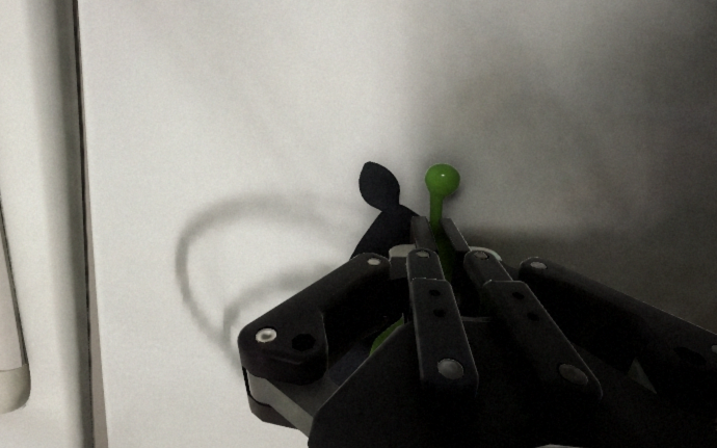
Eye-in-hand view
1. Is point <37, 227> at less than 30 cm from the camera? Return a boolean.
True
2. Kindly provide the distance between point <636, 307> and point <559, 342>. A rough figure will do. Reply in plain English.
Roughly 4 cm in a straight line.
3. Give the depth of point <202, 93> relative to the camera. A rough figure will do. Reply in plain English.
The camera is 15 cm from point <202, 93>.
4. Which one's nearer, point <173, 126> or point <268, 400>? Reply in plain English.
Closer: point <268, 400>
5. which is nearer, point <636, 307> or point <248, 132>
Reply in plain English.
Point <636, 307>.
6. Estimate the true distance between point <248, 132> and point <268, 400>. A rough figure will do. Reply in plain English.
Just about 12 cm.
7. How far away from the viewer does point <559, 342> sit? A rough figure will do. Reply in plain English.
Depth: 8 cm.
